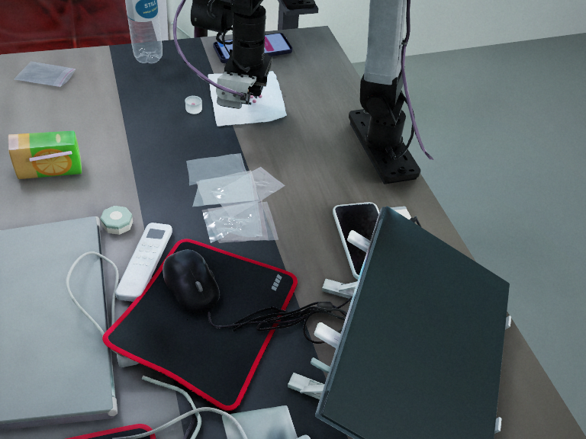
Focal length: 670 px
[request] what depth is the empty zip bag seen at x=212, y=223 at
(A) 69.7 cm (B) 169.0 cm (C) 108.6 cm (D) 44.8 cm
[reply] (C)
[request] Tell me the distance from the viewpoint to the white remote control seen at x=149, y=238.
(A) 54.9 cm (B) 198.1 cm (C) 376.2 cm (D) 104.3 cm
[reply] (D)
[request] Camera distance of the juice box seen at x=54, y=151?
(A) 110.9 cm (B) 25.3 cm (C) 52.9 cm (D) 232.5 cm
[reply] (A)
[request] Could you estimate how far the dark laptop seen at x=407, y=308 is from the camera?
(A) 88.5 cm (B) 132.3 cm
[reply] (A)
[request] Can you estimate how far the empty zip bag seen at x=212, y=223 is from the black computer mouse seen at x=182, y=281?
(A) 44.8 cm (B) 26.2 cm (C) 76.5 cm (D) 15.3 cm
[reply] (D)
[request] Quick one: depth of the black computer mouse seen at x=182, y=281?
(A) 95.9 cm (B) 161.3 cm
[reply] (A)
